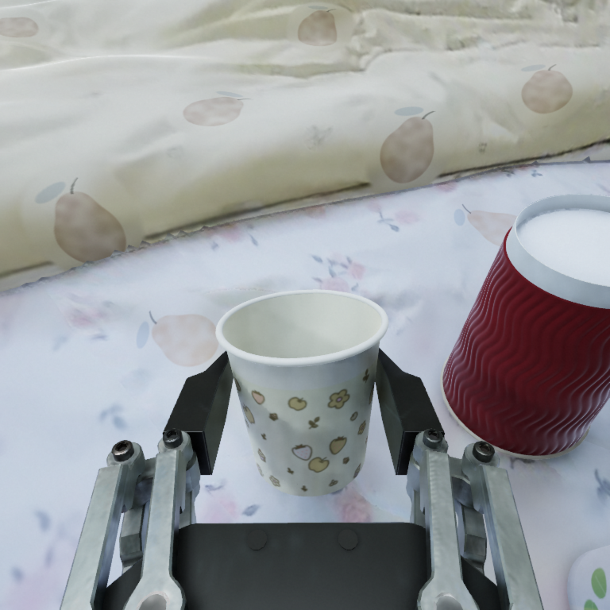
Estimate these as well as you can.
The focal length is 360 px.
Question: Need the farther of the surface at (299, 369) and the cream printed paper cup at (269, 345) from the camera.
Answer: The farther one is the cream printed paper cup at (269, 345).

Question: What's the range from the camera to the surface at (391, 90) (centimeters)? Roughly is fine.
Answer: Roughly 36 centimeters.

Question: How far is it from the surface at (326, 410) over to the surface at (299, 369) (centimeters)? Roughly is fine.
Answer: approx 2 centimeters

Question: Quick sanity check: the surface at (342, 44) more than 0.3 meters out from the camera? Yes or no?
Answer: Yes

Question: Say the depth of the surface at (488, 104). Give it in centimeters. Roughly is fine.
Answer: The depth is 35 centimeters.

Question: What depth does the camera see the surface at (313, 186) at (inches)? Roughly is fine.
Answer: The camera is 13 inches from the surface at (313, 186).

